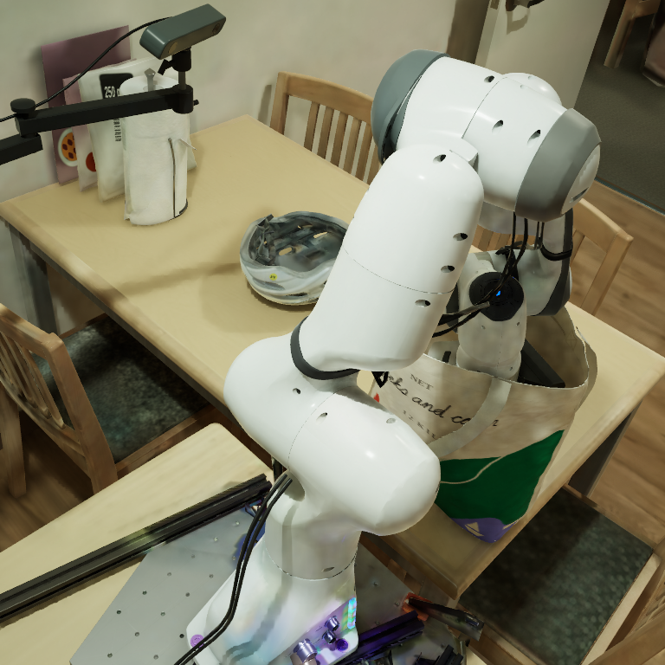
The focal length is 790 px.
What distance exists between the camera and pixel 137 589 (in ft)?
3.42

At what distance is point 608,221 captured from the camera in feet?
5.94

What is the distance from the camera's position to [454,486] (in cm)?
119.2

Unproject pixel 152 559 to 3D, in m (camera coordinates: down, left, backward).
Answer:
(0.310, 0.245, -1.076)

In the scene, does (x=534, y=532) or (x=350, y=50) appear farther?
(x=350, y=50)

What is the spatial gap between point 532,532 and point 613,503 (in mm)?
770

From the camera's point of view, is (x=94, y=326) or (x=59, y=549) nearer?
(x=59, y=549)

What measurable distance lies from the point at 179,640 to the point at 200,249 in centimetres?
93.6

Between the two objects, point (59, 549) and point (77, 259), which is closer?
point (59, 549)

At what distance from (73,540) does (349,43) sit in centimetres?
183.0

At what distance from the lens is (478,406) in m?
1.06

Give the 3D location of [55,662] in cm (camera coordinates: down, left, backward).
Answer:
(40.8, 34.2, -97.4)

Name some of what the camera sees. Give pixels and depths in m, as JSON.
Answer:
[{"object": "chair", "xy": [350, 101], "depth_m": 2.164}]

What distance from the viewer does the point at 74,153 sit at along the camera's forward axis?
1.84 m

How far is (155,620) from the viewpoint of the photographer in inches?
39.90

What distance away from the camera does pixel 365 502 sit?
2.356 ft

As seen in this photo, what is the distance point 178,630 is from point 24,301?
1.24 metres

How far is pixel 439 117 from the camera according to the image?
2.282ft
